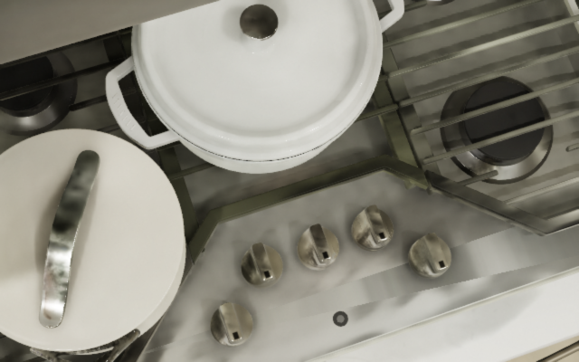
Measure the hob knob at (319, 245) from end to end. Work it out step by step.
True span ≈ 4.5 cm
Opposite edges: (303, 263), (332, 233)
Span in pixels = sqrt((332 - 303)^2 + (263 - 233)^2) = 42 px
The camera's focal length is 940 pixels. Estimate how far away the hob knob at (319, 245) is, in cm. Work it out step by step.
Distance = focal length * true span / span in pixels = 940 * 4.5 / 42 = 100.7 cm
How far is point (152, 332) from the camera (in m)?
0.94
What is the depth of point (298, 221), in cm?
101.8
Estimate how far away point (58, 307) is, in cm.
81.9
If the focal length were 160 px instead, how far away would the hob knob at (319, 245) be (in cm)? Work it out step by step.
Distance = focal length * true span / span in pixels = 160 * 4.5 / 42 = 17.1 cm
